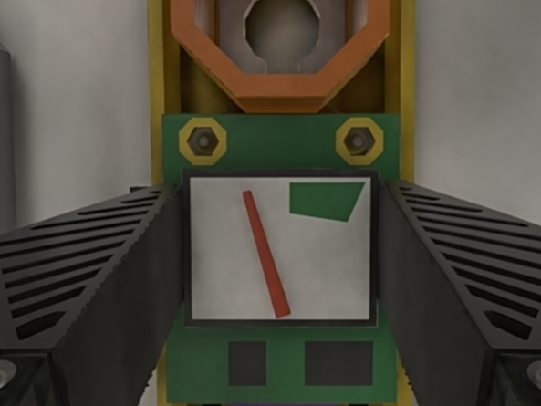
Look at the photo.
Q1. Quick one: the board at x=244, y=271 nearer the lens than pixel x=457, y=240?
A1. No

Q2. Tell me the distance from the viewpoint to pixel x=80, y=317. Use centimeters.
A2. 5.6cm

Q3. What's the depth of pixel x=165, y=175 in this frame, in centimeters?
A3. 12.1cm

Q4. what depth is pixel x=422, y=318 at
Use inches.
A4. 2.9in

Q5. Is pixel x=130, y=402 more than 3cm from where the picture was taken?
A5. Yes

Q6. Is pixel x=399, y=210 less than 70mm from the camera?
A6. No

